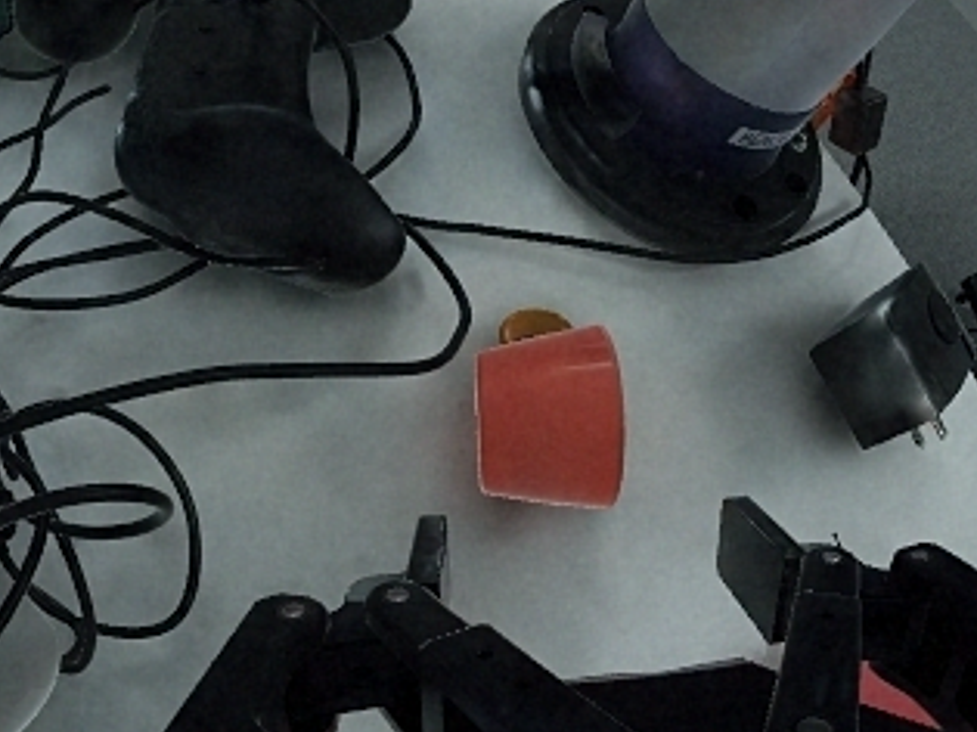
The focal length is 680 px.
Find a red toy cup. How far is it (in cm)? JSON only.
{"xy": [535, 451], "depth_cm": 18.6}
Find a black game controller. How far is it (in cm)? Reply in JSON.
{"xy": [178, 131], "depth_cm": 20.1}
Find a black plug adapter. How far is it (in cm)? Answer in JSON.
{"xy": [882, 392], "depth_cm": 22.8}
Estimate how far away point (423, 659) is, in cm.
9.1
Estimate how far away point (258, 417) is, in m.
0.22
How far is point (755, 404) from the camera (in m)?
0.26
